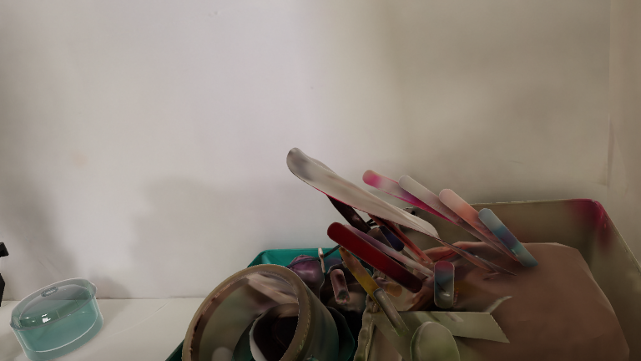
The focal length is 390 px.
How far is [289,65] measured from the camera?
0.336m

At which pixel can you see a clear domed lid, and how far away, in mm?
[57,300], 386 mm

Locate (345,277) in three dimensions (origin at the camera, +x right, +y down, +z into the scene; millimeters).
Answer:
(21, 78, 312)

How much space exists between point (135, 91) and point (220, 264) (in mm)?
198

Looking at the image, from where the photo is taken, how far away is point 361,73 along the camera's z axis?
32.3cm

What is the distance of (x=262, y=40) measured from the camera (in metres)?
0.335

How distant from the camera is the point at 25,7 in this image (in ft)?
1.259

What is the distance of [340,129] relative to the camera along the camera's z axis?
1.124ft

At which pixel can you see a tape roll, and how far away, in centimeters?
(274, 289), 28.9 centimeters

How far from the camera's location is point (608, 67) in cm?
27.9

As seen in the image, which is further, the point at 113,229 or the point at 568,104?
the point at 113,229

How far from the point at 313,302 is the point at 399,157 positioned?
0.152 m

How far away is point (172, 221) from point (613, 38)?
1.378 ft

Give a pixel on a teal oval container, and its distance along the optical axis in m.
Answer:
(42, 340), 0.374 m

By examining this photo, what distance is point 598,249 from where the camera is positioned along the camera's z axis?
0.269 meters

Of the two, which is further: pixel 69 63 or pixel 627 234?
pixel 69 63

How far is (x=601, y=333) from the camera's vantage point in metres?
0.184

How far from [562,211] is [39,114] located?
1.676ft

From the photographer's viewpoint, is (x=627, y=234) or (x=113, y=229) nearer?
(x=627, y=234)

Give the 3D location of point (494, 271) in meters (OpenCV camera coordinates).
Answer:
(0.105, 0.055, 0.234)
